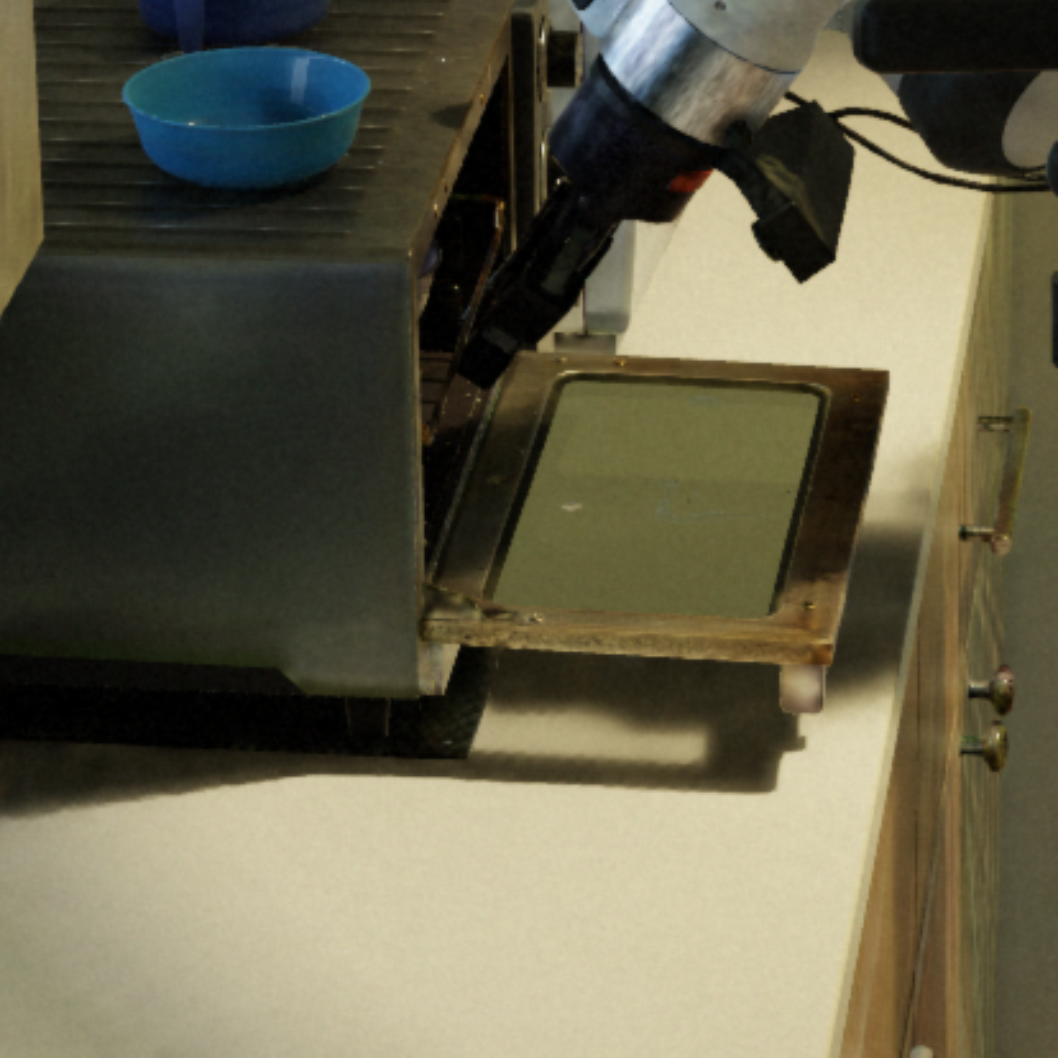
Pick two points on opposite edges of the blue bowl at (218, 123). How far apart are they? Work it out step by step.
Actual size ≈ 10.5 cm
Edge pixels: (135, 126), (360, 112)
Size in pixels = √((360 - 135)² + (126 - 112)²) = 225 px
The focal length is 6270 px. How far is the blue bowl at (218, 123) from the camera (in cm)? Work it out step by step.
Distance = focal length · actual size / size in pixels = 6270 · 10.5 / 225 = 292.6 cm
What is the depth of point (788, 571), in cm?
297.7
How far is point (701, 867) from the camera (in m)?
2.845
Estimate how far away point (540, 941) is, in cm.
278.4
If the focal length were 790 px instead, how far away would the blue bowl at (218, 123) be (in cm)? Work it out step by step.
Distance = focal length · actual size / size in pixels = 790 · 10.5 / 225 = 36.9 cm
